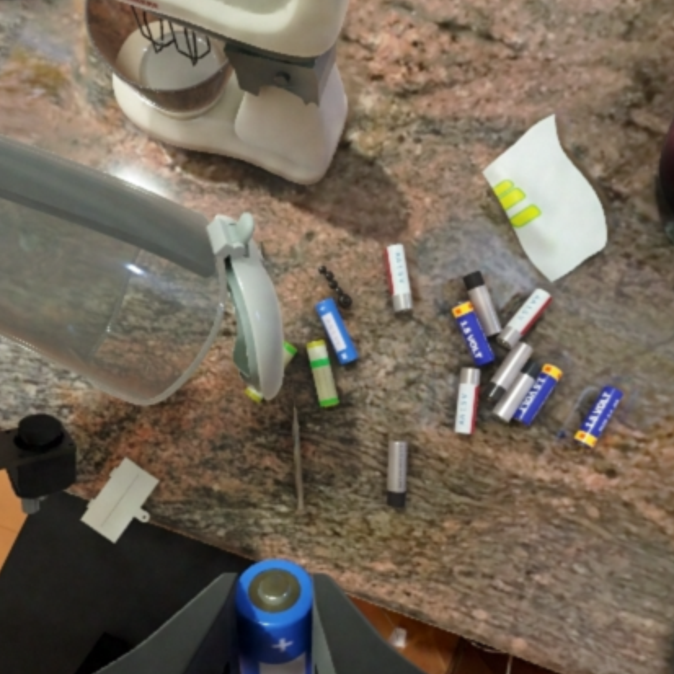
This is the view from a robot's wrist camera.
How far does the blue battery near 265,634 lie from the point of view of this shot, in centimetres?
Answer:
I'd say 8.5 cm.
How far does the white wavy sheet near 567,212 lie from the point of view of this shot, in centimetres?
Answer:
I'd say 40.3 cm.
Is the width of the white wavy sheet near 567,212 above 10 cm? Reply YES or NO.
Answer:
NO
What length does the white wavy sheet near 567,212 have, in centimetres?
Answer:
I make the white wavy sheet near 567,212 about 10.4 cm.
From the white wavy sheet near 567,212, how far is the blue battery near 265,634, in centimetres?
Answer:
I'd say 42.0 cm.
